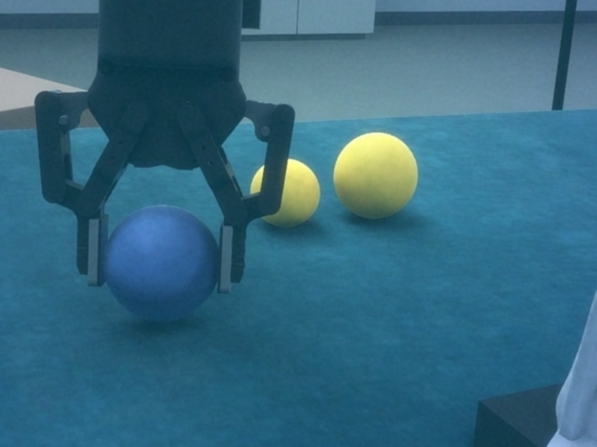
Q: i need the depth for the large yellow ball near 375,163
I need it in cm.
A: About 76.4 cm
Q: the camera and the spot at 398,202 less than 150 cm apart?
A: Yes
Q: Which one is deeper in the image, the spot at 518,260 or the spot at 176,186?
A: The spot at 176,186
